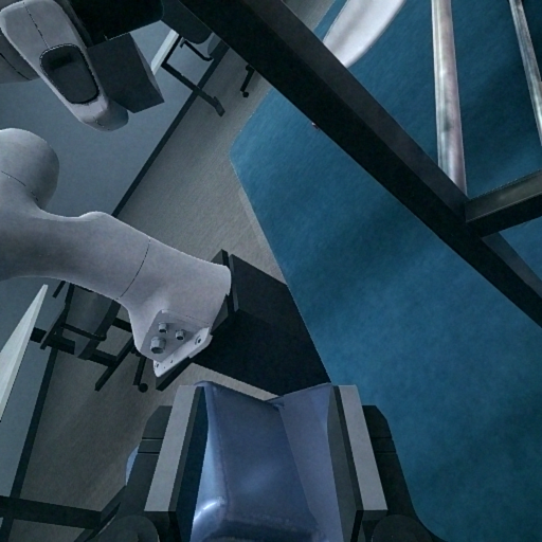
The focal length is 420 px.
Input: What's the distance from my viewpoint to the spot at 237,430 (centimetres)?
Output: approximately 55 centimeters
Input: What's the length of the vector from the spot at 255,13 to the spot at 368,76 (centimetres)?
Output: approximately 61 centimeters
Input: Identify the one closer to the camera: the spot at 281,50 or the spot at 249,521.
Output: the spot at 281,50
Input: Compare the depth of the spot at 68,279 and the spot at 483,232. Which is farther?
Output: the spot at 68,279
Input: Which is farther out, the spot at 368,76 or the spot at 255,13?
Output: the spot at 368,76
